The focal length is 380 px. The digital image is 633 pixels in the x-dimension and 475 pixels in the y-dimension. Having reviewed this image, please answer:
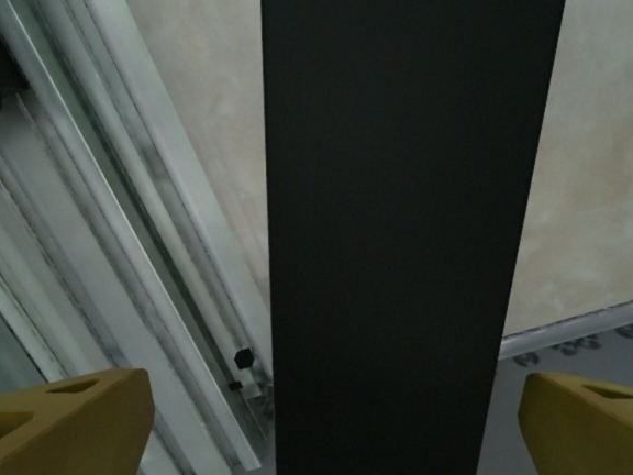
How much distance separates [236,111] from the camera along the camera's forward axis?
0.160 m

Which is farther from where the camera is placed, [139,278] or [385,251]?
[139,278]

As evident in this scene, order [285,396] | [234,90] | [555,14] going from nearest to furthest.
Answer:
[555,14] → [285,396] → [234,90]

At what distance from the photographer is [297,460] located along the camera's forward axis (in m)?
0.077

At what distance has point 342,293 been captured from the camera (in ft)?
0.212

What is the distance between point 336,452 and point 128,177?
16.9 cm

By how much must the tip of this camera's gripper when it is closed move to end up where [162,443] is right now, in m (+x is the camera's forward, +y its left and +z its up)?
(0.144, 0.094, -0.089)

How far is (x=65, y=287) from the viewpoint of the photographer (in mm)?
192

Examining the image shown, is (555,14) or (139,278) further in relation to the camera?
(139,278)

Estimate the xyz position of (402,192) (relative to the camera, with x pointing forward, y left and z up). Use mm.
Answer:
(59, -13, 7)

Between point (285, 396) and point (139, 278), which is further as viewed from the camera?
point (139, 278)

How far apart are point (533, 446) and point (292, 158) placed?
71 mm

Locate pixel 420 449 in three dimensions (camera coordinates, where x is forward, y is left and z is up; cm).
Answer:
(7.4, -2.0, -4.1)

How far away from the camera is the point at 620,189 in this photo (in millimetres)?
164

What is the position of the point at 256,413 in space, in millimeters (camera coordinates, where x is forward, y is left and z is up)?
(240, 38, -111)

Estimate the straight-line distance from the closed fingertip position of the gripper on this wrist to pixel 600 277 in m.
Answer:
0.162

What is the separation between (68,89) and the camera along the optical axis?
0.168 metres

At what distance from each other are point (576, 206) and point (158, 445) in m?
0.252

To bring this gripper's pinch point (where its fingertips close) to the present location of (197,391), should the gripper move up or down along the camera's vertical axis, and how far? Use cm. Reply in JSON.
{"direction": "down", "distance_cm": 5.6}

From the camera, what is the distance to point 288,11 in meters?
0.052

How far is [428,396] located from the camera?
7.0 centimetres

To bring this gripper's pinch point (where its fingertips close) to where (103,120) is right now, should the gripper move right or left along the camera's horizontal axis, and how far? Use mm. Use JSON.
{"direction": "left", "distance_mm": 105}

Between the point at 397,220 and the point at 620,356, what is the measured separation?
227 millimetres

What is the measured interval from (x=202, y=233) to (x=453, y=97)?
0.163 metres

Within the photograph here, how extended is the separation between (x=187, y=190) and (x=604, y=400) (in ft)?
0.580

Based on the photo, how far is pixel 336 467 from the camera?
0.252 feet

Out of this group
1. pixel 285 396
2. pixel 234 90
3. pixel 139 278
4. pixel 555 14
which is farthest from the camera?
pixel 139 278
